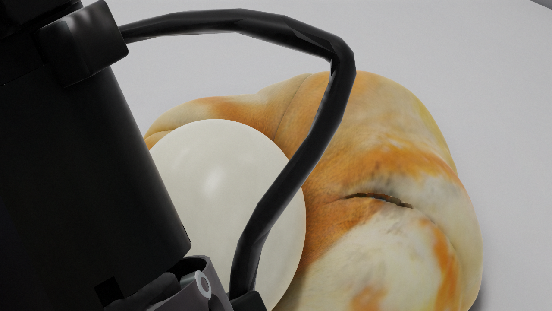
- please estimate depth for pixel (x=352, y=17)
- Measured from the camera, pixel (x=352, y=17) is 690mm away.
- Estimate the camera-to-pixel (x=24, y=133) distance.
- Pixel (x=24, y=133) lies at roughly 312mm from the camera.
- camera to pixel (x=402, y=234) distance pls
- Measured from the camera, pixel (x=402, y=234) is 533mm away.
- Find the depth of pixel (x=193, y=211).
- From where the picture was taken, pixel (x=193, y=211) is about 504mm away.
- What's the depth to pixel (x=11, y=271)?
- Seen from the camera, pixel (x=11, y=271) lies at a depth of 312mm.
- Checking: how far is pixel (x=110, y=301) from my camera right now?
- From the viewpoint of this photo, pixel (x=110, y=301) is 321mm away.
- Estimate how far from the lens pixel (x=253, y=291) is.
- Pixel (x=253, y=291) appears at a camera distance of 350mm.
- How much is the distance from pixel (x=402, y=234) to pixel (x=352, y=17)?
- Going straight from pixel (x=402, y=234) to pixel (x=352, y=17) covers 171mm.
